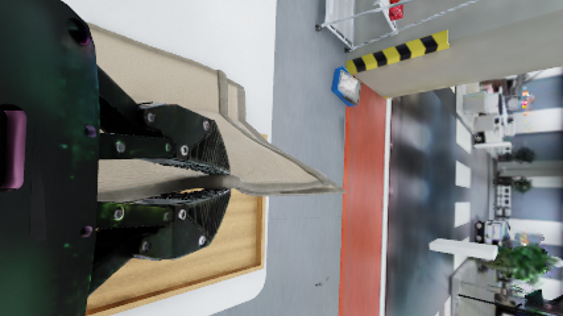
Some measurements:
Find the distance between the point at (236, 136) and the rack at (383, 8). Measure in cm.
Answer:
174.8 centimetres
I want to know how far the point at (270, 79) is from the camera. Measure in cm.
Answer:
59.4 centimetres
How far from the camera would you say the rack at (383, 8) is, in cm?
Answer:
171.2 centimetres
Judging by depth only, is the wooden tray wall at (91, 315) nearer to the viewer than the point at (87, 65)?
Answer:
nope
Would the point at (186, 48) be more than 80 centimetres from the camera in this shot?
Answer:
nope
